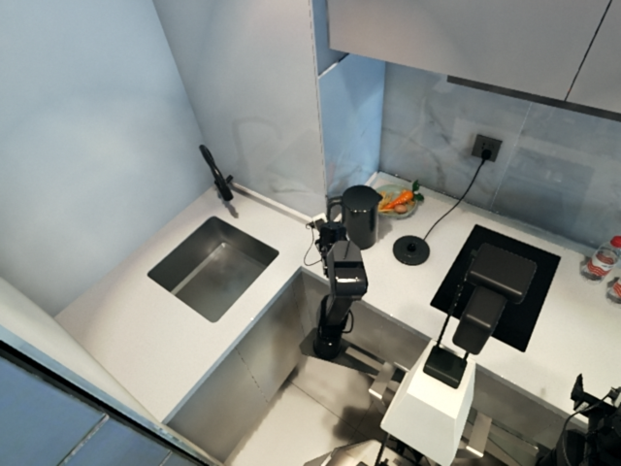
[request] What's the depth to the clear water bottle near (597, 266)?
Options: 4.0ft | 2.0ft
[reply] 4.0ft
[request] Along the viewing direction, how far away is the spot at (410, 125)?
Options: 2.6ft | 4.8ft | 1.4ft
[reply] 4.8ft
[request] By how much does the camera's distance to the spot at (300, 298) exceed its distance to the spot at (17, 373)?
Options: 3.4ft | 1.6ft
[reply] 3.4ft
[request] Out of the spot at (392, 303) and the spot at (254, 47), which is closer in?
Options: the spot at (392, 303) | the spot at (254, 47)
[reply] the spot at (254, 47)
